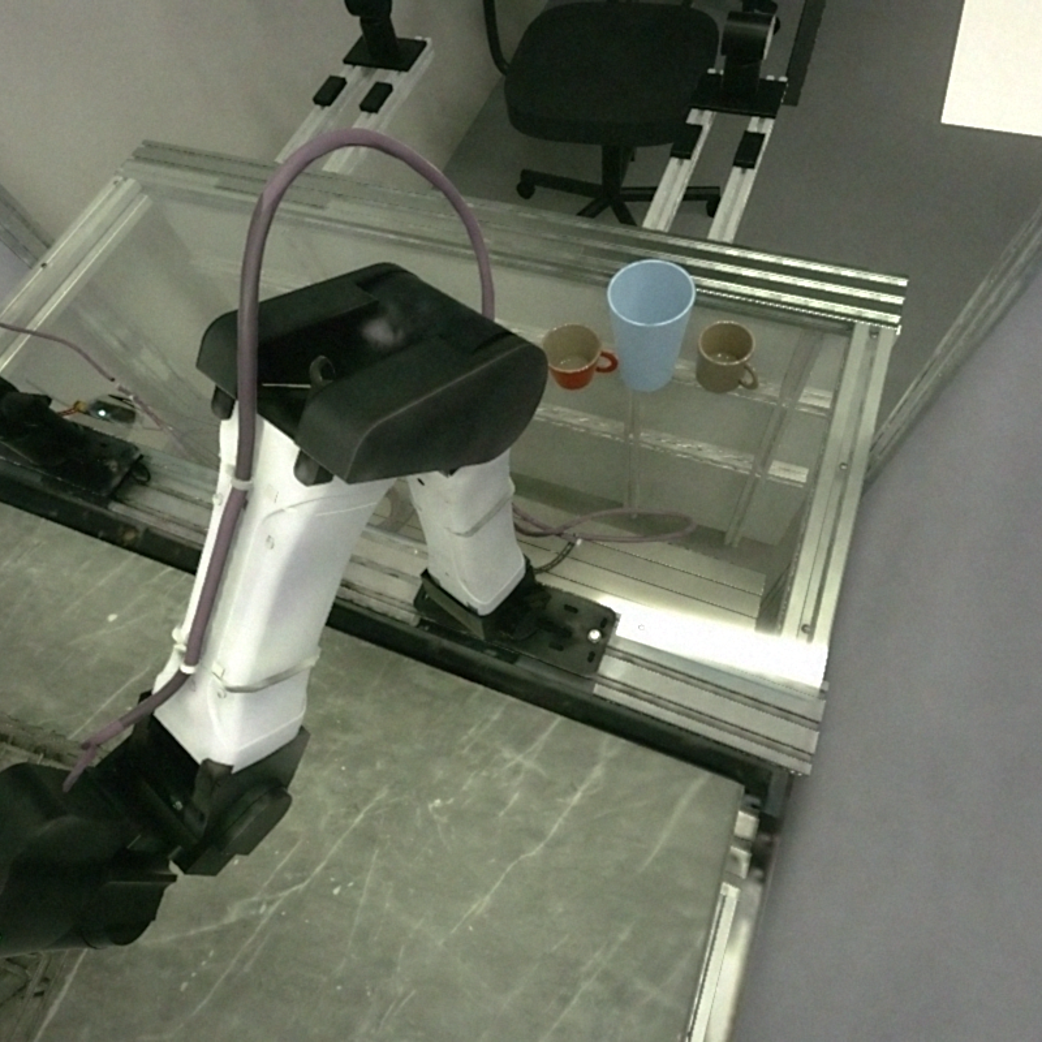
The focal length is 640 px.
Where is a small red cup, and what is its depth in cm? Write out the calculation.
Position in the image: (580, 349)
Edge pixels: (560, 324), (591, 380)
Size in the image = sqrt((591 - 560)^2 + (380 - 324)^2) = 64 px
Physical size ≈ 7.3 cm
Distance from the camera = focal length * physical size / size in the image = 640 * 7.3 / 64 = 73.0 cm
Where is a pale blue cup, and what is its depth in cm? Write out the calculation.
Position in the image: (661, 309)
Edge pixels: (625, 383), (660, 260)
Size in the image = sqrt((660 - 625)^2 + (383 - 260)^2) = 128 px
Physical size ≈ 13.9 cm
Distance from the camera = focal length * physical size / size in the image = 640 * 13.9 / 128 = 69.5 cm
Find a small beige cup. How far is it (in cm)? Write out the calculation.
Position in the image: (723, 364)
Edge pixels: (727, 320), (727, 392)
Size in the image = 392 - 320 = 72 px
Physical size ≈ 7.9 cm
Distance from the camera = focal length * physical size / size in the image = 640 * 7.9 / 72 = 70.2 cm
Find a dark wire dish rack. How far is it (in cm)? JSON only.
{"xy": [54, 741], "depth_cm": 54.9}
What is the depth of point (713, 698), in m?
0.609
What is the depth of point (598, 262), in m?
0.862
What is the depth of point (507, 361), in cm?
27.6
